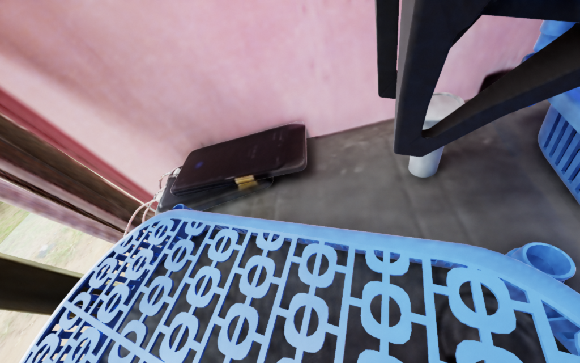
**Camera-to-blue plastic tray at <545, 297> range? Reply in plain English.**
The blue plastic tray at <545, 297> sits 2.9 inches from the camera.

**For the log: distance between the blue plastic tray at <545, 297> and the black phone at <227, 167>? Reply in plain English.**
Measured point to point, the blue plastic tray at <545, 297> and the black phone at <227, 167> are 9.7 inches apart.

**Give the depth of the black phone at <227, 167> relative to the camera. Reply in plain English.**
From the lens, the black phone at <227, 167> is about 9.7 inches away.

**What's the depth to the spot at <476, 265>? Reply in plain English.**
From the viewpoint of this photo, the spot at <476, 265> is 3.3 inches away.

**How far is the spot at <46, 342> from where the picture was taken? Reply in plain English.**
Relative to the camera, the spot at <46, 342> sits at a depth of 5.2 inches.

